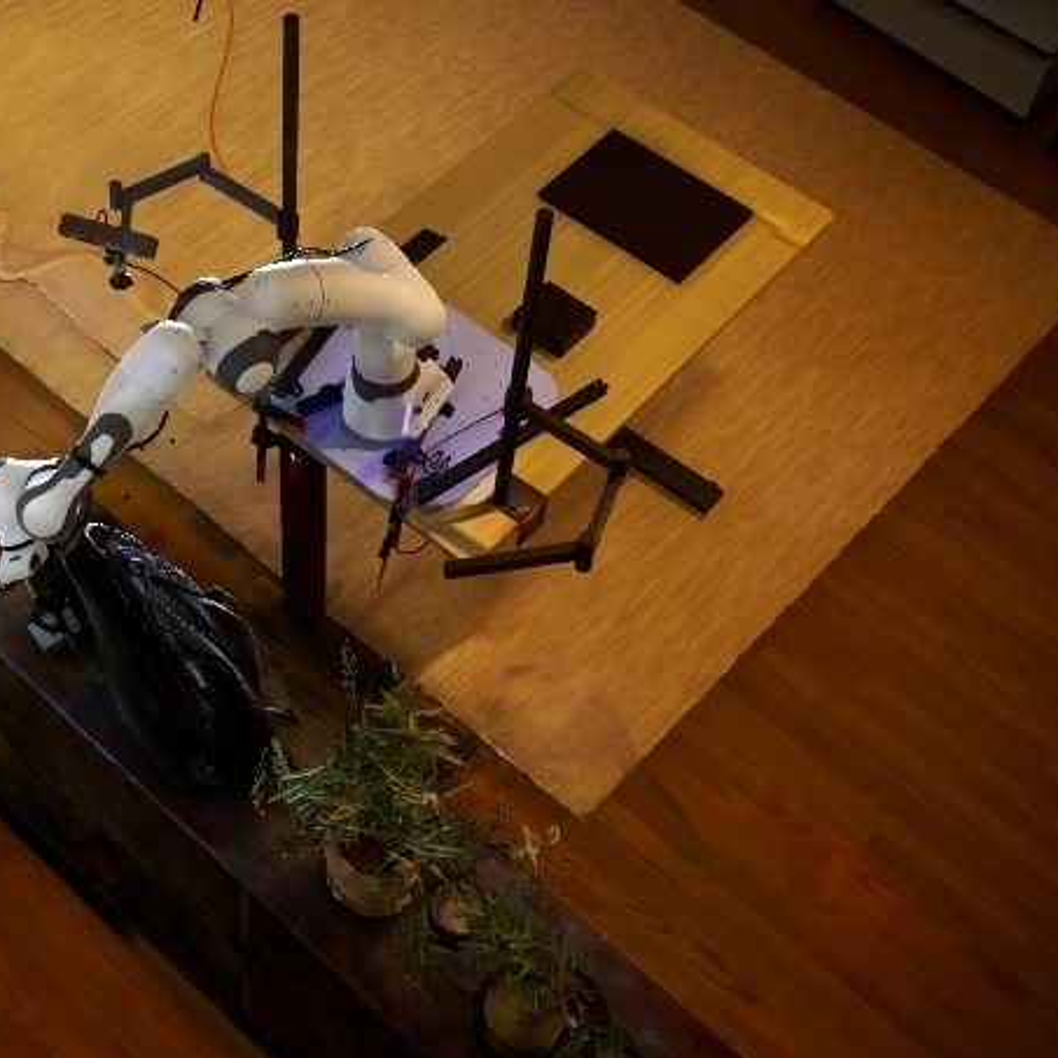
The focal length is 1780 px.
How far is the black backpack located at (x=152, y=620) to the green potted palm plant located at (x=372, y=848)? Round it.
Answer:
51 cm
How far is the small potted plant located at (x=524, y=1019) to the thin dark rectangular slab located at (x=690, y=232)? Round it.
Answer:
173 cm
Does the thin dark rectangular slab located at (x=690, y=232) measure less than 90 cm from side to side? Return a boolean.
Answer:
true
